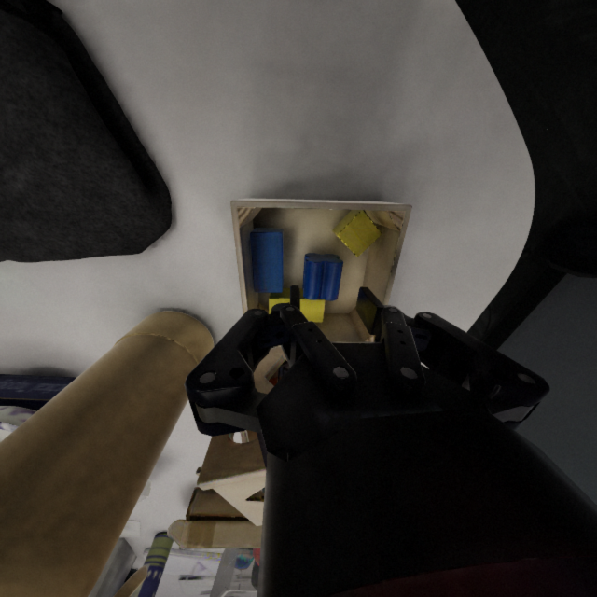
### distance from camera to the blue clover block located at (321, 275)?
It's roughly 19.9 centimetres from the lens.

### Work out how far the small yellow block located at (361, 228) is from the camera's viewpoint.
18.4 centimetres from the camera.

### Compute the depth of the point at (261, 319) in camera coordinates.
Its depth is about 11.2 centimetres.

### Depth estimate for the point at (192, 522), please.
It's 38.9 centimetres away.

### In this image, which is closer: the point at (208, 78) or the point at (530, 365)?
Should be the point at (208, 78).

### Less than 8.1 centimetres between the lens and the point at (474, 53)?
no

